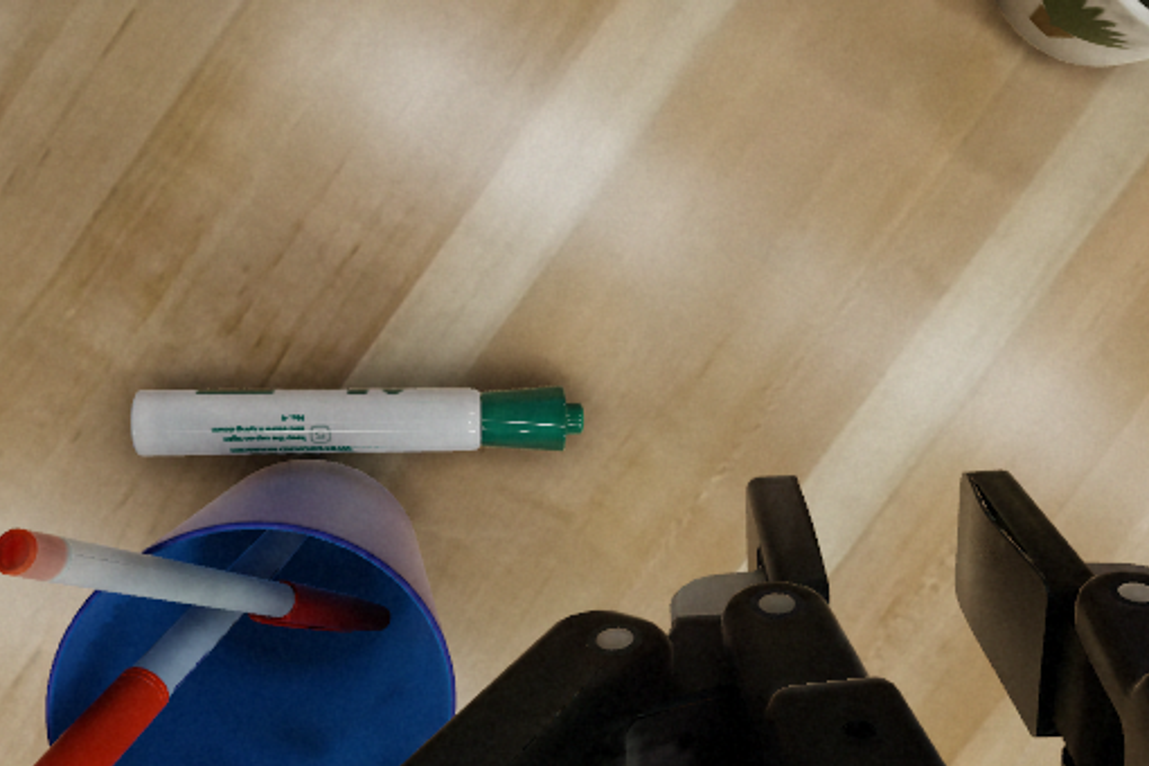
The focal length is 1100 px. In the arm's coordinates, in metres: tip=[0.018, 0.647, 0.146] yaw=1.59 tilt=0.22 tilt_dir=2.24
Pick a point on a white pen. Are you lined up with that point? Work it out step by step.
White pen: at (174, 586)
Spot straight below the gripper: (664, 368)
Offset right in the picture ≈ -0.118 m
Offset up in the picture ≈ -0.021 m
Picture right, in the arm's axes = (cos(yaw), sin(yaw)) = (cos(1.59), sin(1.59)) = (-0.019, 1.000)
Picture up, in the arm's axes = (-sin(yaw), cos(yaw)) = (-1.000, -0.019)
Move = offset right × picture right + offset up × picture up = -0.118 × (-0.019, 1.000) + (-0.021) × (-1.000, -0.019) = (0.023, -0.118) m
New position = tip + move = (0.018, 0.647) + (0.023, -0.118) = (0.041, 0.529) m
Distance to move = √(0.023² + (-0.118)²) = 0.120 m
Lined up (within 0.02 m)? 0.120 ≥ 0.02, so no
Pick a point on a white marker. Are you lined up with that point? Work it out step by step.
White marker: at (199, 429)
Spot straight below the gripper: (664, 368)
Offset right in the picture ≈ -0.129 m
Offset up in the picture ≈ -0.005 m
Picture right, in the arm's axes = (cos(yaw), sin(yaw)) = (cos(1.59), sin(1.59)) = (-0.019, 1.000)
Picture up, in the arm's axes = (-sin(yaw), cos(yaw)) = (-1.000, -0.019)
Move = offset right × picture right + offset up × picture up = -0.129 × (-0.019, 1.000) + (-0.005) × (-1.000, -0.019) = (0.007, -0.129) m
New position = tip + move = (0.018, 0.647) + (0.007, -0.129) = (0.025, 0.518) m
Distance to move = √(0.007² + (-0.129)²) = 0.129 m
Lined up (within 0.02 m)? 0.129 ≥ 0.02, so no
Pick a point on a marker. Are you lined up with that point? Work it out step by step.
Marker: at (183, 647)
Spot straight below the gripper: (664, 368)
Offset right in the picture ≈ -0.125 m
Offset up in the picture ≈ -0.043 m
Picture right, in the arm's axes = (cos(yaw), sin(yaw)) = (cos(1.59), sin(1.59)) = (-0.019, 1.000)
Picture up, in the arm's axes = (-sin(yaw), cos(yaw)) = (-1.000, -0.019)
Move = offset right × picture right + offset up × picture up = -0.125 × (-0.019, 1.000) + (-0.043) × (-1.000, -0.019) = (0.045, -0.124) m
New position = tip + move = (0.018, 0.647) + (0.045, -0.124) = (0.063, 0.523) m
Distance to move = √(0.045² + (-0.124)²) = 0.132 m
Lined up (within 0.02 m)? 0.132 ≥ 0.02, so no
